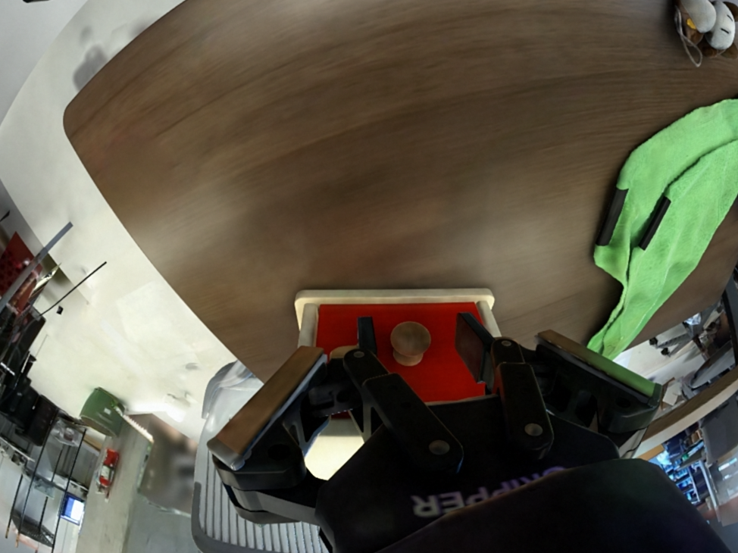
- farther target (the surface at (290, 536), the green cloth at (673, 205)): surface at (290, 536)
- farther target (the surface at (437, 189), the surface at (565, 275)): surface at (565, 275)
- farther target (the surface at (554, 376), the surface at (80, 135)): surface at (80, 135)
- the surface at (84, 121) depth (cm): 13
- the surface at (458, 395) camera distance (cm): 17
